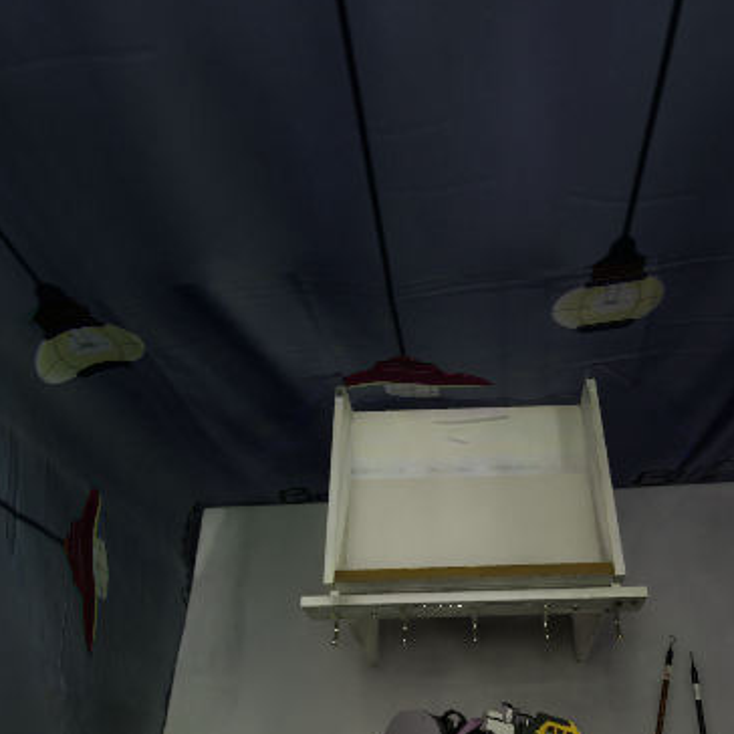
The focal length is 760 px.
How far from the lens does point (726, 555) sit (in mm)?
1182

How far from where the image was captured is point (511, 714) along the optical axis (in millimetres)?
799

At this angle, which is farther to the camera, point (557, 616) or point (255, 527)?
point (255, 527)

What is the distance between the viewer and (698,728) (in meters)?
1.053

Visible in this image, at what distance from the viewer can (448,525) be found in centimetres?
93.3

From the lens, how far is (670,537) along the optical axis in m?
1.211

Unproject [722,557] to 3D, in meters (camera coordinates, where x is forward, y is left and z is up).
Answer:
(1.181, -0.570, -0.308)

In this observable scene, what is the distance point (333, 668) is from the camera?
1.175 metres

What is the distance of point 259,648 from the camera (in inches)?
47.62

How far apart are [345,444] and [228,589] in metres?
0.457

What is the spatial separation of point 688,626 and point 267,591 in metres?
0.670

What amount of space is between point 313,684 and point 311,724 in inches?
2.26

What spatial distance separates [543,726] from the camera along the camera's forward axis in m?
0.786

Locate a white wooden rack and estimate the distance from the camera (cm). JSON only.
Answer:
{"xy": [545, 507], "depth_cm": 92.6}

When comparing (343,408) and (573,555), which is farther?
(343,408)

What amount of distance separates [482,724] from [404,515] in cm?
27.7

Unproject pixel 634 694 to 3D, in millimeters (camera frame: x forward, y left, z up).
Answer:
(1091, -395, -488)

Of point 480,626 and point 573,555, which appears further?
point 480,626
